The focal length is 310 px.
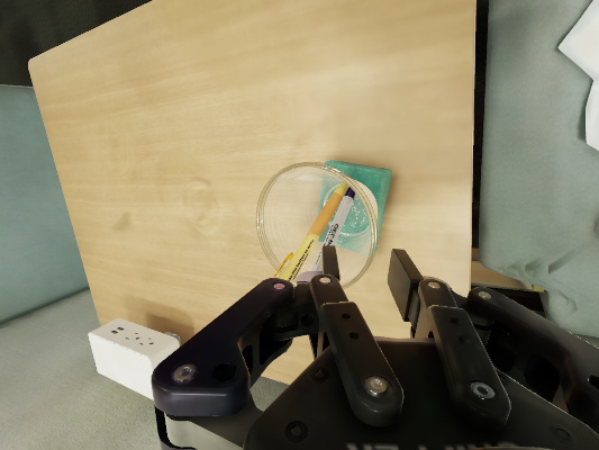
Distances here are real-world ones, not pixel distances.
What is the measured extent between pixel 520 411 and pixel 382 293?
238 mm

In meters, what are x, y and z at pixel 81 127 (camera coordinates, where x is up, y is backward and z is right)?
(0.149, -0.502, -0.331)

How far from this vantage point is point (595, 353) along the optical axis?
8.7 centimetres

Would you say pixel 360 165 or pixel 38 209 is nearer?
pixel 360 165

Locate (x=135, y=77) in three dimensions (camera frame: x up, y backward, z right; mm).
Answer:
(189, -414, -207)

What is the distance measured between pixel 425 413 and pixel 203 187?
14.62 inches

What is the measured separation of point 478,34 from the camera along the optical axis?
0.79m

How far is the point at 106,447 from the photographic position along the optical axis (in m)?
0.47

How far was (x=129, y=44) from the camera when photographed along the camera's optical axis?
0.40m

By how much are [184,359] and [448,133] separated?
0.805 ft

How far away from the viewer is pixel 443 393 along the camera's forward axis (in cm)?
7.7

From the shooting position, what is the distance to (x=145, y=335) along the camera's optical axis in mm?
451

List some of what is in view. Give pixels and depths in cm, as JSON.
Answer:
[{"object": "purple capped pen", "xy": [332, 233], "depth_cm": 24.4}, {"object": "yellow pen", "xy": [337, 194], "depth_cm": 26.3}]

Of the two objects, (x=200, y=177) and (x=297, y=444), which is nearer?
(x=297, y=444)

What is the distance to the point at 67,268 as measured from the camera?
1006 mm

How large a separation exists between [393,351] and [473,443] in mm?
30

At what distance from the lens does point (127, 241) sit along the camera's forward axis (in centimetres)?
51.5

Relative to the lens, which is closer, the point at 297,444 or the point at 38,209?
the point at 297,444
